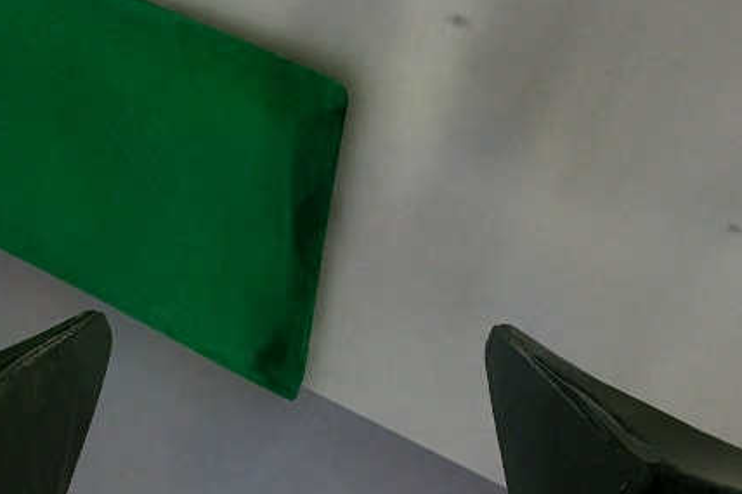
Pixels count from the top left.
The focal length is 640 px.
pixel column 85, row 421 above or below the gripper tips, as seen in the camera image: below
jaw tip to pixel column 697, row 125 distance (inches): 4.2
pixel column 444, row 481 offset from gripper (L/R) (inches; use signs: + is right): 2.8
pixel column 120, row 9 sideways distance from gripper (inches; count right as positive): -2.3
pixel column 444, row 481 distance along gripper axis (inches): 1.9
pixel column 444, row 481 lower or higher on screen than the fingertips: lower
